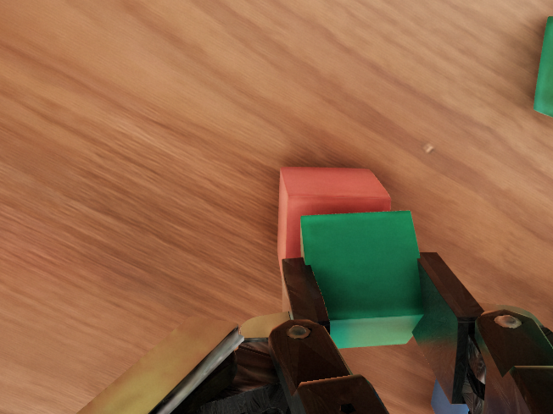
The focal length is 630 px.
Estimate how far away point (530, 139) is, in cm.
20.2
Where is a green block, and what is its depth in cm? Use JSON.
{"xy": [345, 250], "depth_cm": 16.1}
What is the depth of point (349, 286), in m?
0.156
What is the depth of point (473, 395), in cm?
12.7
